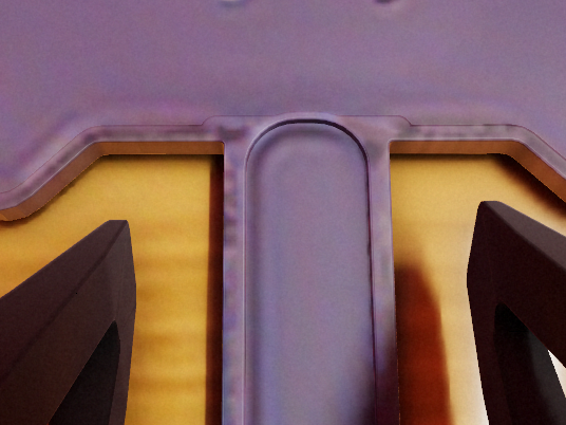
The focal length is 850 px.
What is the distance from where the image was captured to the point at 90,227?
139 millimetres

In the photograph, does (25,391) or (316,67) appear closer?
(25,391)

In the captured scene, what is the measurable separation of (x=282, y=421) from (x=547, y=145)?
5.9cm

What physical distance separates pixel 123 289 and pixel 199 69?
1.68 inches

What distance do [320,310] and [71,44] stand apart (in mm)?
59

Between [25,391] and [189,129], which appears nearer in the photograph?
[25,391]

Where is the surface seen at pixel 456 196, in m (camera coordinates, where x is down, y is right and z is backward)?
(-0.003, 0.029, -0.142)

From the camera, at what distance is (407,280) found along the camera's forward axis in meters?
0.138

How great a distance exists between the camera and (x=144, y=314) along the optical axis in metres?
0.136

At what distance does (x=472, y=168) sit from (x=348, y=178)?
23 millimetres

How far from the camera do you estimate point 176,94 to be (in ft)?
0.448

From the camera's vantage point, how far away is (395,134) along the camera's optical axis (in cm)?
13.4

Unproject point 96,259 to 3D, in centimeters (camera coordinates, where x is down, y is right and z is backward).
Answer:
(0.5, -2.1, -9.7)

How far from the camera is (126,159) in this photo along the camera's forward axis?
0.467ft

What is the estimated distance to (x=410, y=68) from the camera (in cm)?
13.8

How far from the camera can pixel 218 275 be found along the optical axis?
0.138 meters

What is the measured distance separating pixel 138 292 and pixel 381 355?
1.59 inches

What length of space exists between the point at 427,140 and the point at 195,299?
4.4 centimetres

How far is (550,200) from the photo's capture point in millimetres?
142

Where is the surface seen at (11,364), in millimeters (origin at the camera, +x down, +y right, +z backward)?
(12, -22, -69)

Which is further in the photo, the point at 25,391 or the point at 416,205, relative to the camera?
the point at 416,205
